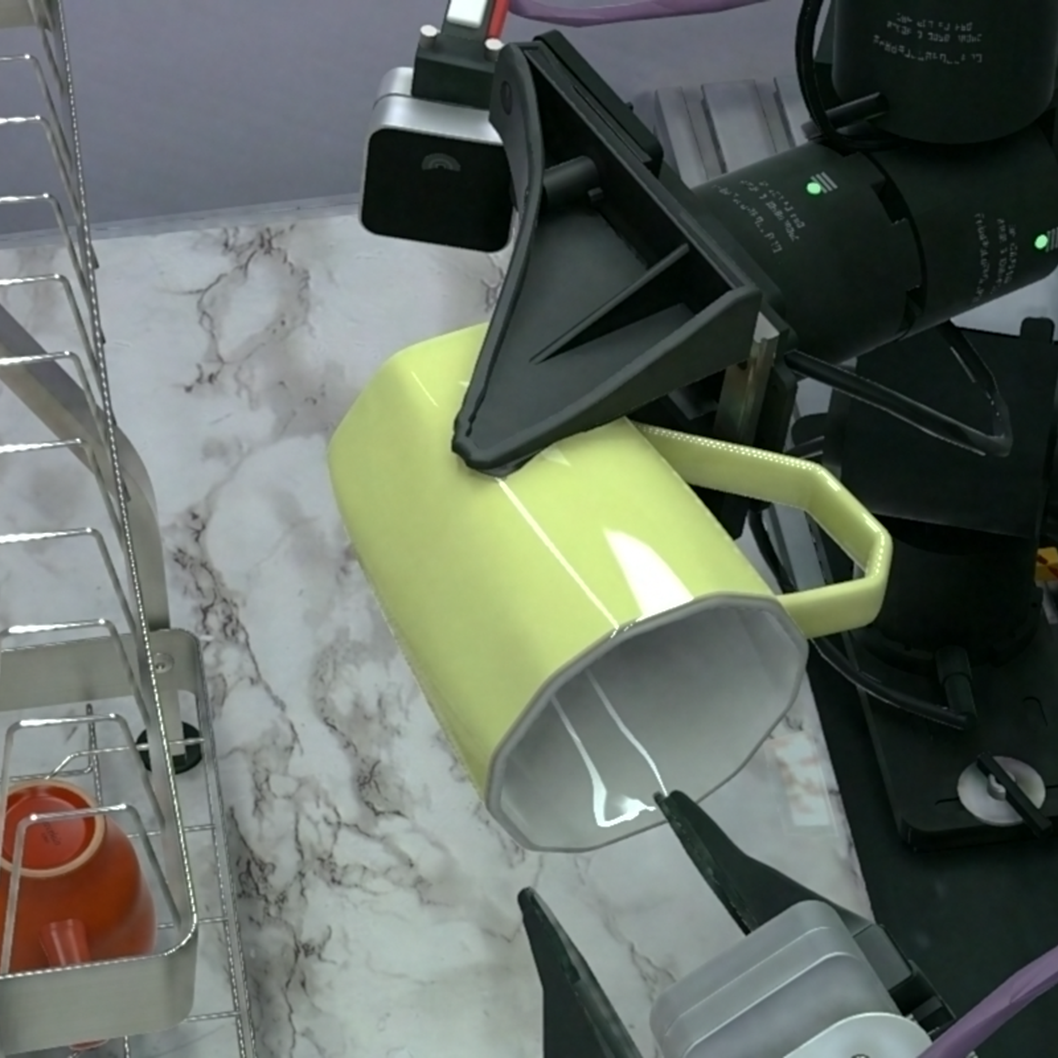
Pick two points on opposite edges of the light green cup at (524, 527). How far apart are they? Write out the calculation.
Physical size: about 12.7 cm
Endpoints: (365, 387), (765, 739)
Size in pixels = sqrt((765 - 365)^2 + (739 - 387)^2) = 533 px
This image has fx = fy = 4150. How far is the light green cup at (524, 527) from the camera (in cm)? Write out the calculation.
Depth = focal length * physical size / size in pixels = 4150 * 12.7 / 533 = 98.9 cm
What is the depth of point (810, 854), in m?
1.396
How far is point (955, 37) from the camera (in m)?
1.029
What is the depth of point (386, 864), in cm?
139.3
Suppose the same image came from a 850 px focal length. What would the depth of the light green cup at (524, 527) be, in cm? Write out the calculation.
Depth = focal length * physical size / size in pixels = 850 * 12.7 / 533 = 20.3 cm
